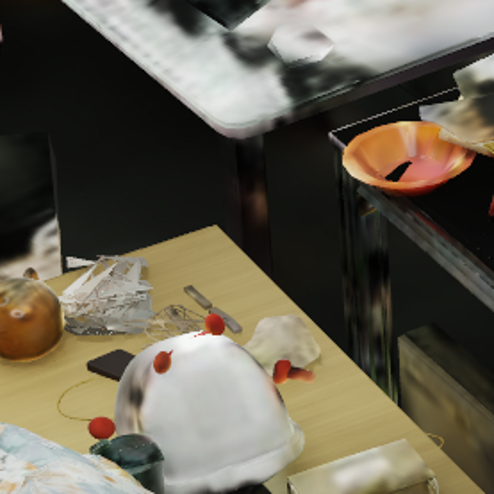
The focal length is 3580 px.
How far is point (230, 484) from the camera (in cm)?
430.2
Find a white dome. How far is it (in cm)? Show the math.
Position in the image: (222, 430)
Edge pixels: (140, 351), (279, 471)
Size in pixels = √((279 - 140)² + (471 - 351)²) = 184 px
True size ≈ 22.4 cm
Distance = focal length · true size / size in pixels = 3580 · 22.4 / 184 = 435.8 cm
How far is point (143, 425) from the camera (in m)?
4.294
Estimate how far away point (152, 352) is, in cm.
431.8
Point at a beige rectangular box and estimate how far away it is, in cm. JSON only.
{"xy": [389, 482], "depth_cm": 429.9}
